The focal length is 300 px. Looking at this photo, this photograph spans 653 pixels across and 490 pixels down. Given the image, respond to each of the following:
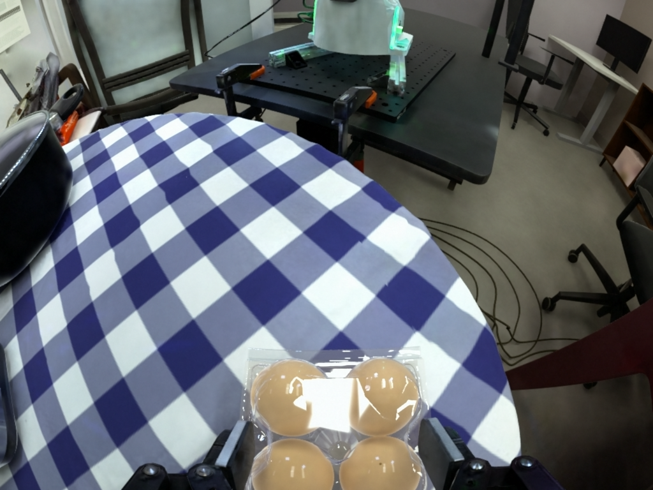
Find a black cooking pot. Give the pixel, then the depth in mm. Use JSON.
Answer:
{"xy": [23, 219], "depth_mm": 198}

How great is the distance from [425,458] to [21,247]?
409 millimetres

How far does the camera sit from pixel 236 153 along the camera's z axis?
0.330 metres

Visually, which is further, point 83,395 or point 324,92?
point 324,92

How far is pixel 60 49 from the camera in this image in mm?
818

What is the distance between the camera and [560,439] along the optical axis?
0.679 metres

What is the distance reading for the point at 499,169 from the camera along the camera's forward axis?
4.892 feet

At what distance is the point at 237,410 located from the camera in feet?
0.578

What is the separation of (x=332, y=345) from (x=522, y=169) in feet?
6.110

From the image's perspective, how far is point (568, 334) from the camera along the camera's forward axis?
922mm

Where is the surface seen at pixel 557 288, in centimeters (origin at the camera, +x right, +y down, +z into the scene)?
(104.8, 19.6, 104.9)

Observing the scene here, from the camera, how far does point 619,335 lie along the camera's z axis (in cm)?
38.2

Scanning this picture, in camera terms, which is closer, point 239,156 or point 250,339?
point 250,339

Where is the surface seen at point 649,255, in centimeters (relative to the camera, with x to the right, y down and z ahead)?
(114.0, 3.7, 59.0)

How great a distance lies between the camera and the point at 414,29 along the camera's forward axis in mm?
738

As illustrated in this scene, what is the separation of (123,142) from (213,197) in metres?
0.233

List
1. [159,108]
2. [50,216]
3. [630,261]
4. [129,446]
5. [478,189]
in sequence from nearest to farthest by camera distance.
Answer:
[129,446] → [50,216] → [630,261] → [159,108] → [478,189]

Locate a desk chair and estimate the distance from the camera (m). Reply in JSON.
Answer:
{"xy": [634, 231], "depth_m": 0.653}

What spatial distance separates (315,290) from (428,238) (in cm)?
11.3
